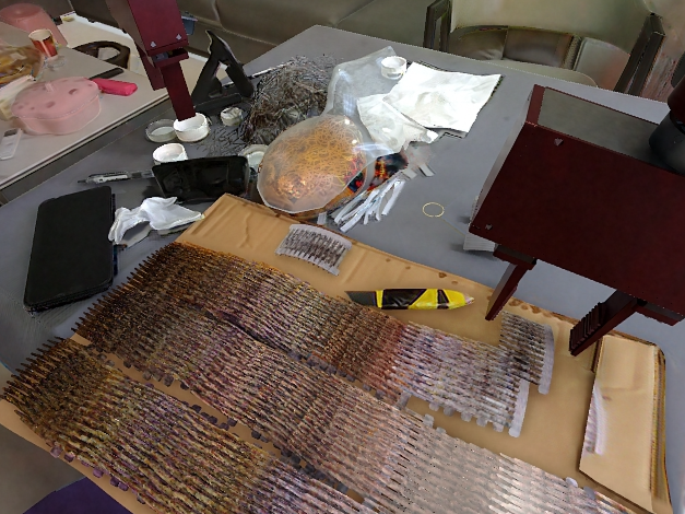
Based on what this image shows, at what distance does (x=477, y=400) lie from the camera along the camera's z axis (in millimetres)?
338

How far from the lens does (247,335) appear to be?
384mm

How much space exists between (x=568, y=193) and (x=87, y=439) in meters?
0.348

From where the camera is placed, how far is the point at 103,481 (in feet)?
1.039

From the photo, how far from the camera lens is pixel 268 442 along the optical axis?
330 millimetres

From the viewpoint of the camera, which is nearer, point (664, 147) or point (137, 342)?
point (664, 147)

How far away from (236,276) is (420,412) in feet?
0.644

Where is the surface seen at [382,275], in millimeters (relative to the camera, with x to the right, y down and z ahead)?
(38, 17, 433)

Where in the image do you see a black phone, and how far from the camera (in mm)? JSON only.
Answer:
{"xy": [54, 275], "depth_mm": 451}

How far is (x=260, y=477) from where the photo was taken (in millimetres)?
305

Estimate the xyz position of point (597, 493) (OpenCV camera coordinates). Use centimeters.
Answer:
(15.8, 14.6, 28.7)

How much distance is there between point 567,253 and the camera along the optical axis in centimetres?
27.6

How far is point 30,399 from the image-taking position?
0.346 metres

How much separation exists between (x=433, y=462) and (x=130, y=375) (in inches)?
9.52

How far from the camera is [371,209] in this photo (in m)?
0.507

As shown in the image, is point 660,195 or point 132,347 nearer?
point 660,195

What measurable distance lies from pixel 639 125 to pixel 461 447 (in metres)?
0.223
